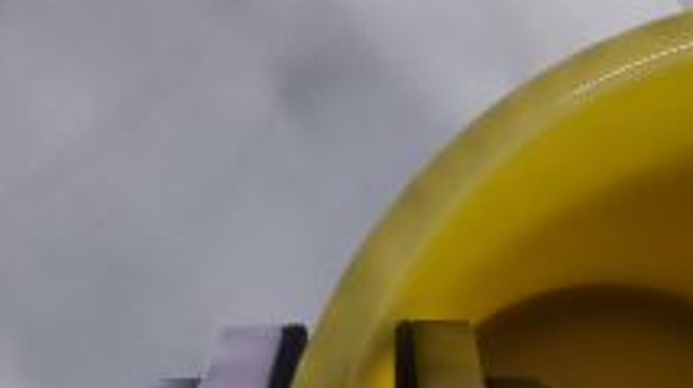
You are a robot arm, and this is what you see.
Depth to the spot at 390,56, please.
The camera is 0.188 m from the spot at 390,56.
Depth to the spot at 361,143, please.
The camera is 0.184 m from the spot at 361,143.
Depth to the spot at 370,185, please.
The camera is 0.183 m from the spot at 370,185.
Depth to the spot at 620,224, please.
The camera is 0.109 m from the spot at 620,224.
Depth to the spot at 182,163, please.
The camera is 0.177 m from the spot at 182,163.
